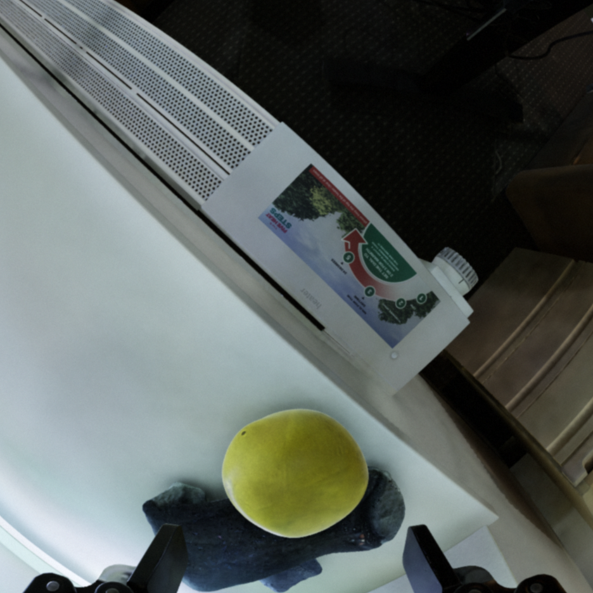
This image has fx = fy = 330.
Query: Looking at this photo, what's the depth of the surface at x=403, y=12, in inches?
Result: 28.9 inches
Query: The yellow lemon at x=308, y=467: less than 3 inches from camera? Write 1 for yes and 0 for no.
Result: 0
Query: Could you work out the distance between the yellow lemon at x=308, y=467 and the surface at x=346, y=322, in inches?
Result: 8.9 inches
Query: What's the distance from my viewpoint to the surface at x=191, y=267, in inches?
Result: 6.4 inches
